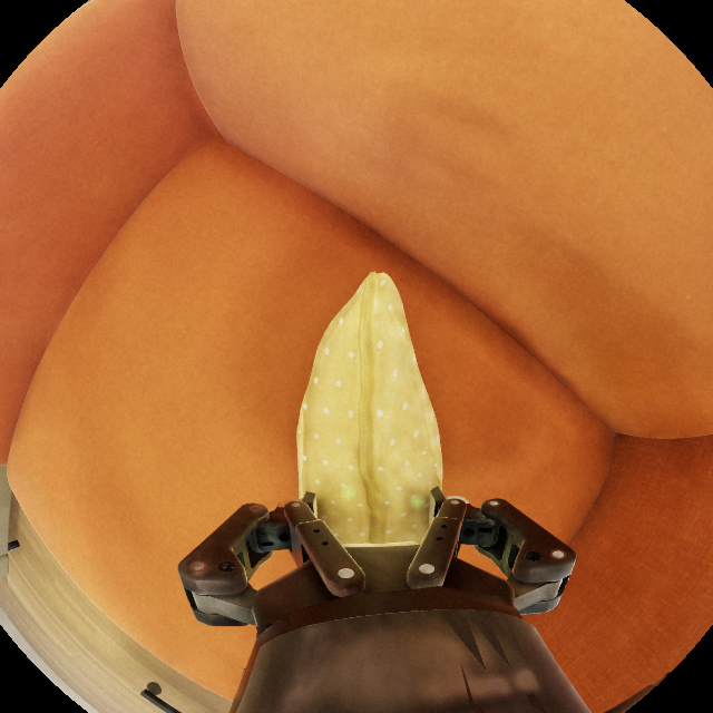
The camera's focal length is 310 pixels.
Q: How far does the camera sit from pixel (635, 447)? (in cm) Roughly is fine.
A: about 20 centimetres
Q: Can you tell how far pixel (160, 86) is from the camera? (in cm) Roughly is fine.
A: about 15 centimetres
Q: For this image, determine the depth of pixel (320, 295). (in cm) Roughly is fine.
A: about 21 centimetres
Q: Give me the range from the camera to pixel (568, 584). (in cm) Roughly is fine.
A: about 17 centimetres
